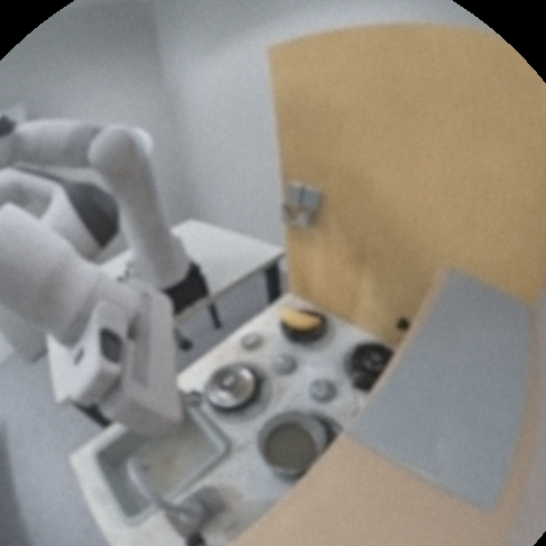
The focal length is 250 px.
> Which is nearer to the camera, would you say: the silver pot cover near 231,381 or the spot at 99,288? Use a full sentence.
From the camera's viewpoint, the closer of the silver pot cover near 231,381 and the spot at 99,288 is the spot at 99,288.
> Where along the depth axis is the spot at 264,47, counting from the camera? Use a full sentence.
The picture puts the spot at 264,47 at a depth of 111 centimeters.
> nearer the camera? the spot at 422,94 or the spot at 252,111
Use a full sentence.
Between the spot at 252,111 and the spot at 422,94, the nearer to the camera turns out to be the spot at 422,94.
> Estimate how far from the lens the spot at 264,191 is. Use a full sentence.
The spot at 264,191 lies at roughly 178 centimeters from the camera.
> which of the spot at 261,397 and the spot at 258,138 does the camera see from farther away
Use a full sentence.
Out of the spot at 261,397 and the spot at 258,138, the one further from the camera is the spot at 258,138.
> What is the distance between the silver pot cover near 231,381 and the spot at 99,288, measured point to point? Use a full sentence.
The silver pot cover near 231,381 and the spot at 99,288 sit about 28 centimeters from each other.
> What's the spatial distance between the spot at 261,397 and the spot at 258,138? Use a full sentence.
The spot at 261,397 and the spot at 258,138 sit about 164 centimeters from each other.
